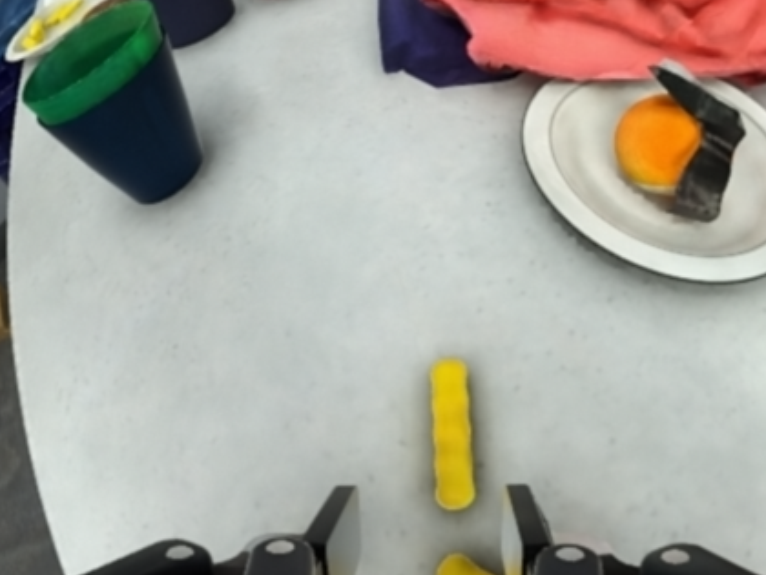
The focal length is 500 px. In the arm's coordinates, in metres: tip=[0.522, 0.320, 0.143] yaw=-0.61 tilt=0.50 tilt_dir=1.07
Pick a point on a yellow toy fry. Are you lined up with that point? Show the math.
Yellow toy fry: pixel (451, 479)
Spot straight below the gripper: (443, 527)
Gap right in the image ~ 0.004 m
Gap up in the image ~ 0.016 m
Image right, in the arm's axes = (cos(yaw), sin(yaw)) = (cos(-0.61), sin(-0.61)) = (0.820, -0.573)
Image up, in the arm's axes = (-sin(yaw), cos(yaw)) = (0.573, 0.820)
Move = gap right * image right + gap up * image up = 0.004 * (0.820, -0.573) + 0.016 * (0.573, 0.820) = (0.012, 0.011) m
New position = tip + move = (0.522, 0.320) + (0.012, 0.011) = (0.534, 0.331) m
Distance to move = sqrt(0.012**2 + 0.011**2) = 0.016 m
Lined up (within 0.02 m)? 0.016 < 0.02, so yes
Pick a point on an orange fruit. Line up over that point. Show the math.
Orange fruit: pixel (699, 159)
Spot straight below the gripper: (443, 527)
Gap right in the image ~ 0.110 m
Gap up in the image ~ 0.136 m
Image right, in the arm's axes = (cos(yaw), sin(yaw)) = (cos(-0.61), sin(-0.61)) = (0.820, -0.573)
Image up, in the arm's axes = (-sin(yaw), cos(yaw)) = (0.573, 0.820)
Move = gap right * image right + gap up * image up = 0.110 * (0.820, -0.573) + 0.136 * (0.573, 0.820) = (0.168, 0.048) m
New position = tip + move = (0.522, 0.320) + (0.168, 0.048) = (0.690, 0.368) m
Distance to move = sqrt(0.168**2 + 0.048**2) = 0.175 m
Lined up before moving (within 0.02 m)? 0.175 >= 0.02, so no
